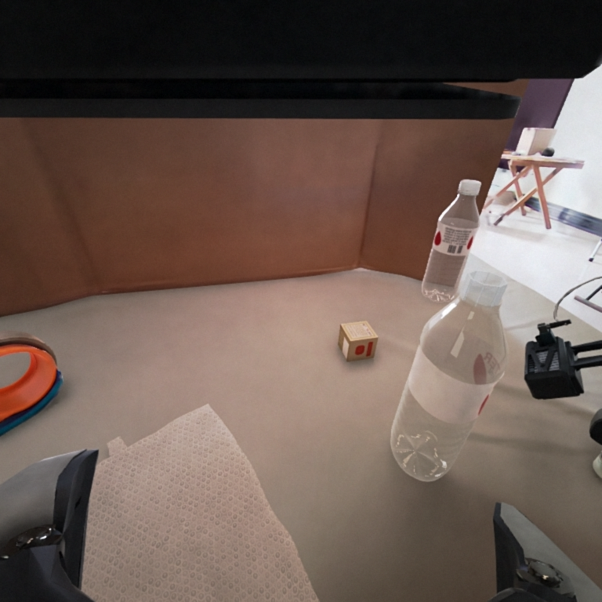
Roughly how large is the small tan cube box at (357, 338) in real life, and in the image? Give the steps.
Actual size ≈ 5.8 cm
Opposite edges: (355, 322), (360, 359)
Size in pixels = √((360 − 355)² + (359 − 322)²) = 37 px
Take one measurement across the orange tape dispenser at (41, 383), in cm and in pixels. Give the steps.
Actual size ≈ 6.2 cm
Opposite edges: (12, 383), (62, 383)
Size in pixels = 62 − 12 = 50 px
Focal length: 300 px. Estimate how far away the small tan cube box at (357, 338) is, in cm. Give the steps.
Depth = focal length × actual size ÷ size in pixels = 300 × 5.8 ÷ 37 = 47.0 cm
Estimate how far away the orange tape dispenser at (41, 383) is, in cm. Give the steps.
Depth = focal length × actual size ÷ size in pixels = 300 × 6.2 ÷ 50 = 37.2 cm
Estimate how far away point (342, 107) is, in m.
0.019
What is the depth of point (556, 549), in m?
0.074
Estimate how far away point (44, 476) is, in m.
0.071
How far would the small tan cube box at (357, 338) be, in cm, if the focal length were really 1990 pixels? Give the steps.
Depth = focal length × actual size ÷ size in pixels = 1990 × 5.8 ÷ 37 = 311.9 cm
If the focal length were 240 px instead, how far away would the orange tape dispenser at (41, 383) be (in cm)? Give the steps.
Depth = focal length × actual size ÷ size in pixels = 240 × 6.2 ÷ 50 = 29.8 cm
